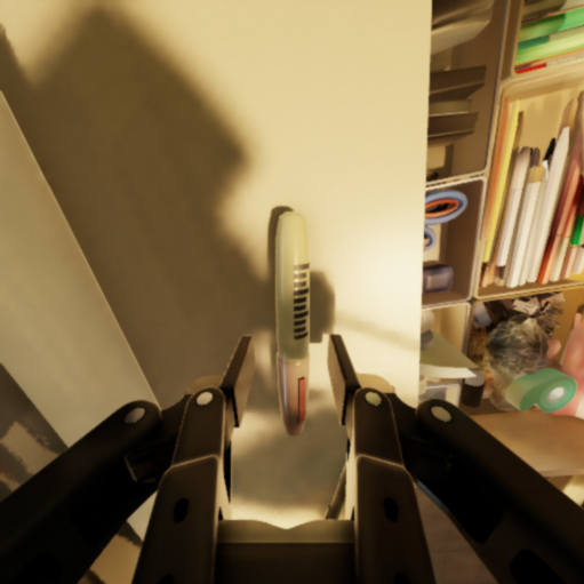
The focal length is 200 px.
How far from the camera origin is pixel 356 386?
0.243 feet

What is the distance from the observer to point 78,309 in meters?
0.085

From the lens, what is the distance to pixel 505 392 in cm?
31.3

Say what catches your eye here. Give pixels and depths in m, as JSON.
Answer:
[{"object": "large marker", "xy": [293, 334], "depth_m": 0.106}, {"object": "crumpled clear plastic bag", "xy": [524, 337], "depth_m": 0.262}, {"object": "large scissors", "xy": [438, 199], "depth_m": 0.248}, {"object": "pen", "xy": [506, 269], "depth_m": 0.265}]

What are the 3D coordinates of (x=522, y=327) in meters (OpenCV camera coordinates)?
(0.305, 0.047, 0.264)

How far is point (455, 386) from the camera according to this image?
33.7 centimetres

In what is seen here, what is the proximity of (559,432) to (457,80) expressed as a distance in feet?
1.631

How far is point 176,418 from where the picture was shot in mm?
65

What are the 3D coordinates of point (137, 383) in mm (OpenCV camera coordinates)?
(-84, 50, 109)

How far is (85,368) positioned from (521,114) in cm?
42.4

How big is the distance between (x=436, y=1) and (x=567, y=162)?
0.224 metres

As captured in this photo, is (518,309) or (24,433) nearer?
(24,433)

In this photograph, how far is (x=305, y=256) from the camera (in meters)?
0.096

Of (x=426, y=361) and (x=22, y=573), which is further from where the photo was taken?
(x=426, y=361)

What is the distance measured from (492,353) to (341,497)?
11.42 inches

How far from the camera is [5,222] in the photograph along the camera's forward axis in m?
0.066

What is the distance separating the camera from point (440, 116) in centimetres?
21.4

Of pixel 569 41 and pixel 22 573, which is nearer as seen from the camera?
pixel 22 573
